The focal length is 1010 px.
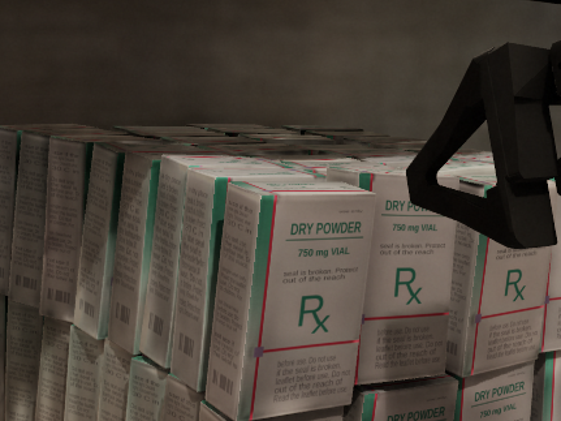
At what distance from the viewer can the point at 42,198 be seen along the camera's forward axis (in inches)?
26.09

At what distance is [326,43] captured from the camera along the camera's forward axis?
0.90 metres

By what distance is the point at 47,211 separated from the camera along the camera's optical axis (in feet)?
2.13

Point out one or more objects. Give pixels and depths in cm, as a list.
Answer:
- white box [266, 334]: 49.0 cm

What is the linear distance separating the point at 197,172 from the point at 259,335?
0.310ft

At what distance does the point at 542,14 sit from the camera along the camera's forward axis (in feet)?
3.43

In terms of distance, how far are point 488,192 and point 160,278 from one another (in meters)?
0.27

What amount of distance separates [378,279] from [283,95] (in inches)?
14.83

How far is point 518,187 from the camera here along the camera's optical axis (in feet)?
1.07

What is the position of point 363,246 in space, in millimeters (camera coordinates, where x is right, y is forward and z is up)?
(42, 509, -18)

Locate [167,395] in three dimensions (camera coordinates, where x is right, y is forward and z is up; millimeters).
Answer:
(-58, 552, -95)

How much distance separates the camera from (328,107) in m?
0.91

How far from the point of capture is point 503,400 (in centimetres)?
60.6

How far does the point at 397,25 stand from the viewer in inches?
36.92
